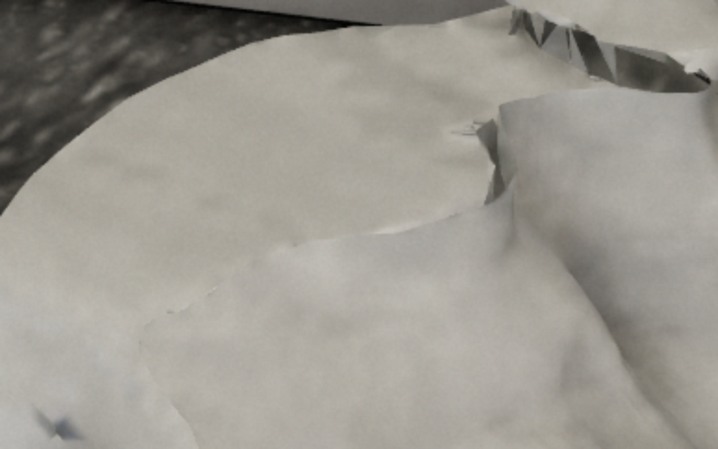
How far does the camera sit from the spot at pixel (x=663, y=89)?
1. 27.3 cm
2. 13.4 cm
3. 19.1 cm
3
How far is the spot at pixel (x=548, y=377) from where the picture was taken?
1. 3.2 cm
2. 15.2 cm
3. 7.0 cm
2
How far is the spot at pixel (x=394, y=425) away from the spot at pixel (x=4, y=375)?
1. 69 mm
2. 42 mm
2
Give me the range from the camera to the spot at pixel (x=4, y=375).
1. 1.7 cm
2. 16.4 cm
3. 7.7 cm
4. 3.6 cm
2
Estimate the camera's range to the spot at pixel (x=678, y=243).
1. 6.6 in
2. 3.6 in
1
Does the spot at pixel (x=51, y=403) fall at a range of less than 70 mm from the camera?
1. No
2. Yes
1
